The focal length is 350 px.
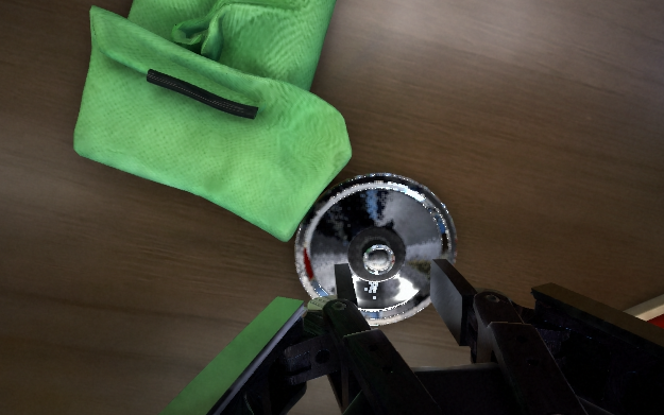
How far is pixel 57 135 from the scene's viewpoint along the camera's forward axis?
18.8 cm

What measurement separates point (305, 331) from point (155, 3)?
0.166 m

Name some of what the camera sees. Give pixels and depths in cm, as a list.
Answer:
- green towel (254, 142): 17.1 cm

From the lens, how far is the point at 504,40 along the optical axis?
184 millimetres

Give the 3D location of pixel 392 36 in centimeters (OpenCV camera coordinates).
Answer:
(3.2, -9.0, 18.2)

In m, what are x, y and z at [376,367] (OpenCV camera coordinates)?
(0.011, 0.038, 0.082)

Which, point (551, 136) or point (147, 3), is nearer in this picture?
point (147, 3)

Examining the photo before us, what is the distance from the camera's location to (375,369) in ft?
0.266

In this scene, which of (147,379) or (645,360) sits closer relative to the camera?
(645,360)

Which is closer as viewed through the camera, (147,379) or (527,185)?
(527,185)

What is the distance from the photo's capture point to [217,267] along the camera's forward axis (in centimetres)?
21.2

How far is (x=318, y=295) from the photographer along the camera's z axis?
0.215 metres

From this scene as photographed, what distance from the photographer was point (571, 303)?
10.7cm

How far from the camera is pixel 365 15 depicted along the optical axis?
0.179 metres

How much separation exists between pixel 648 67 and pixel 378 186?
0.161m

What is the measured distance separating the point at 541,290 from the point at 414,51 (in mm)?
133

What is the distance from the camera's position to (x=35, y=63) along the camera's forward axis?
0.179m

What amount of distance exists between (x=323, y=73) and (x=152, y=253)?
0.145 meters
